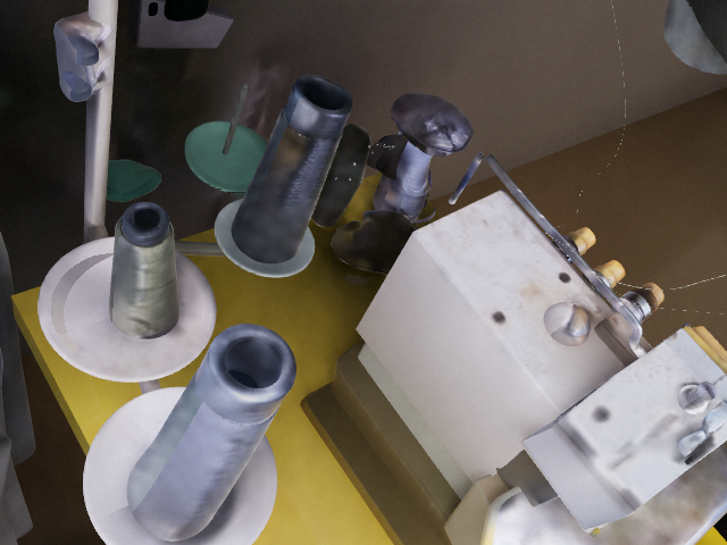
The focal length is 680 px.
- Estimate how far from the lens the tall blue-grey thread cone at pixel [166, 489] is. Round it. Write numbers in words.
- thirty-nine centimetres
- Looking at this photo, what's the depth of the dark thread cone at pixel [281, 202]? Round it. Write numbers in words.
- fifty-five centimetres
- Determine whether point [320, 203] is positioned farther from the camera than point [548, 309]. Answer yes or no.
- yes
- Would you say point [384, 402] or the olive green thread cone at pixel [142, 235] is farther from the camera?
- point [384, 402]
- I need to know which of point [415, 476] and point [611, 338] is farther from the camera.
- point [415, 476]
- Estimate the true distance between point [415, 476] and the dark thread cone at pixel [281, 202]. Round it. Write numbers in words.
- twenty-six centimetres
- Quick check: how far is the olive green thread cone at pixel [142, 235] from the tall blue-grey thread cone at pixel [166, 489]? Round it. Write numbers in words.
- fifteen centimetres
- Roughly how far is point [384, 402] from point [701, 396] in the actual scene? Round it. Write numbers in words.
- twenty-nine centimetres
